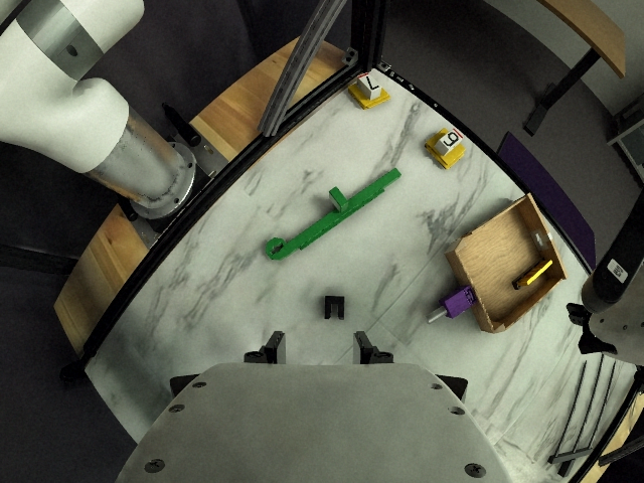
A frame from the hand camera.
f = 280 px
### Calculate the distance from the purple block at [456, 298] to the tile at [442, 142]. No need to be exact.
21 cm

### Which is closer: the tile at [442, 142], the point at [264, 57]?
the tile at [442, 142]

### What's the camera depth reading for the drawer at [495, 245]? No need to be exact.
35 cm

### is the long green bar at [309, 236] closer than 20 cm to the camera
no

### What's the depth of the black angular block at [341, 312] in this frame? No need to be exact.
33 cm

